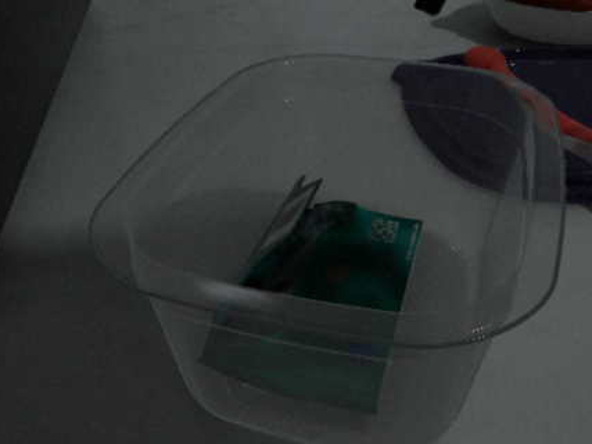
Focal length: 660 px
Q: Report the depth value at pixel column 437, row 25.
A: 49.9 cm from the camera.
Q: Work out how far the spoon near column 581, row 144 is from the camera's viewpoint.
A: The spoon near column 581, row 144 sits about 30.0 cm away.
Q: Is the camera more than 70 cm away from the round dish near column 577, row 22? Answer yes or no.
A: no
